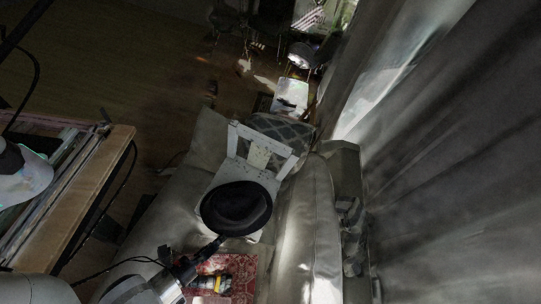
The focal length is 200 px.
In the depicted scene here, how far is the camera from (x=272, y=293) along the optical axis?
2.486ft

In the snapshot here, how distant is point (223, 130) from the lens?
106.0 centimetres

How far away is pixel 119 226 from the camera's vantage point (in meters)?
0.985

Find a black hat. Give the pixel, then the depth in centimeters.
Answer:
(220, 205), 66.3 centimeters

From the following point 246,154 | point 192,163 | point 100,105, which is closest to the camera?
point 246,154

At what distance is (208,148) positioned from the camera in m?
1.069

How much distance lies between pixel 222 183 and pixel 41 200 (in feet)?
1.687

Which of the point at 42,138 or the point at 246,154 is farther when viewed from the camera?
the point at 246,154

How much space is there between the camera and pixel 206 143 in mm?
1069

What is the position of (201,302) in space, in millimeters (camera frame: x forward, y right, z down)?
(677, -239, 521)

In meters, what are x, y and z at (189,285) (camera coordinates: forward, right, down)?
(0.710, -0.294, 0.482)

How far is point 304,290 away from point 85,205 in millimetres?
716

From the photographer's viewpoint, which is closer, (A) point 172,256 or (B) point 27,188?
(B) point 27,188

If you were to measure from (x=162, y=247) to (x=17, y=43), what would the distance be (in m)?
0.850

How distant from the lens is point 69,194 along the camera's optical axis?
0.604 metres

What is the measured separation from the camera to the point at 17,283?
9.60 inches

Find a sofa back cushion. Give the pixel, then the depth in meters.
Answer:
[313, 256], 0.649 meters

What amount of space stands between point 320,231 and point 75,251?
2.583 feet

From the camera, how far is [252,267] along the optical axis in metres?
0.812

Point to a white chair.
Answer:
(246, 169)
